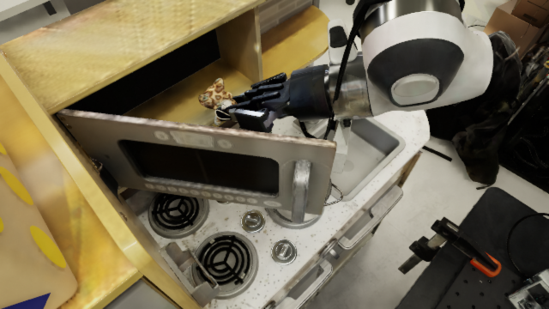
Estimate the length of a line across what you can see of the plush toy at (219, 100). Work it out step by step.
Physical size ≈ 4.1 cm
Edges: (209, 108), (231, 93)
Size in pixels = √((231 − 209)² + (108 − 93)²) = 27 px
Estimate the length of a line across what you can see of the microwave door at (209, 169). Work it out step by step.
Physical size ≈ 30.8 cm
Edges: (89, 155), (328, 183)
Size in pixels = √((328 − 89)² + (183 − 155)²) = 241 px
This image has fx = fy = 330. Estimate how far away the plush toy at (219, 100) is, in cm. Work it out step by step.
Depth = focal length × physical size ÷ size in pixels = 330 × 4.1 ÷ 27 = 50.1 cm
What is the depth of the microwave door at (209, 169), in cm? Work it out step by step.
Depth = focal length × physical size ÷ size in pixels = 330 × 30.8 ÷ 241 = 42.2 cm
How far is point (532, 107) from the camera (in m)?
1.226
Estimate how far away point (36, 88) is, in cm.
37.6
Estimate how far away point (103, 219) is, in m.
0.238
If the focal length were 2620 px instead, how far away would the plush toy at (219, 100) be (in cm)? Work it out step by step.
Depth = focal length × physical size ÷ size in pixels = 2620 × 4.1 ÷ 27 = 397.9 cm
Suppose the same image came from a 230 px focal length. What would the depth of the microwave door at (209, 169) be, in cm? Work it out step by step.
Depth = focal length × physical size ÷ size in pixels = 230 × 30.8 ÷ 241 = 29.4 cm
